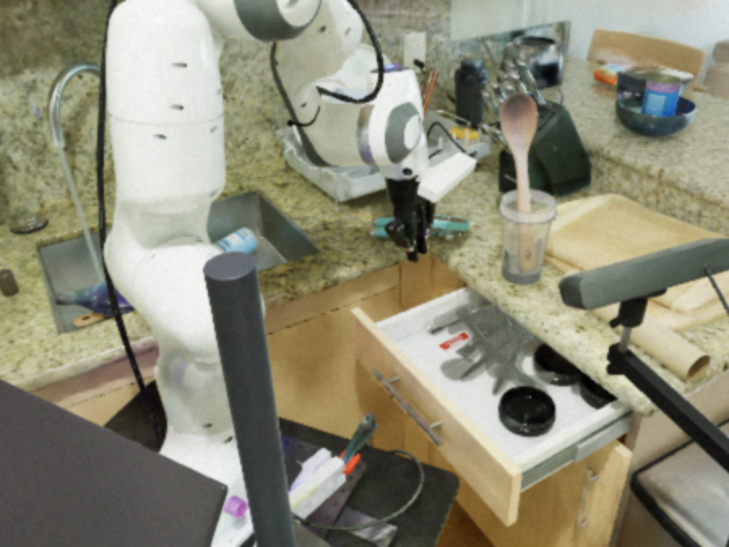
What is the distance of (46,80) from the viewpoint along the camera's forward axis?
4.609ft

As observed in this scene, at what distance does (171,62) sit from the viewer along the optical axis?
0.584 metres

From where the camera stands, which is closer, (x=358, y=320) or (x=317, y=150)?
(x=317, y=150)

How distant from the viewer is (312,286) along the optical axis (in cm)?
124.6

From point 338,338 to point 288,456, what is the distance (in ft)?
1.340

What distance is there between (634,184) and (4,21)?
1378mm

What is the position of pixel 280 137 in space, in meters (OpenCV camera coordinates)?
(-0.219, -0.354, 1.668)

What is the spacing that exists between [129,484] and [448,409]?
1.977 ft

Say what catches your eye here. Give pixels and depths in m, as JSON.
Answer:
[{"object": "black lid", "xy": [525, 404], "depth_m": 1.106}, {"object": "clear container", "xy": [526, 237], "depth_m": 1.131}, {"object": "cabinet drawer", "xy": [408, 372], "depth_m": 1.084}]

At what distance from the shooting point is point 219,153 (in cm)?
65.7

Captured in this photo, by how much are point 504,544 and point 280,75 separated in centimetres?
121.5

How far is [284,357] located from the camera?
1.337m

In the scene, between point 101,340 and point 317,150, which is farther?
point 101,340

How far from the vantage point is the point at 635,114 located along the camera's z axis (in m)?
1.439

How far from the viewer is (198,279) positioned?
0.646m

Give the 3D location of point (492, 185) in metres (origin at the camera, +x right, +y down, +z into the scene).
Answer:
(0.314, -0.215, 1.563)

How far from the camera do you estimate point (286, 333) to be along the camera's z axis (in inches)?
51.55

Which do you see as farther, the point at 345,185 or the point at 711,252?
the point at 345,185
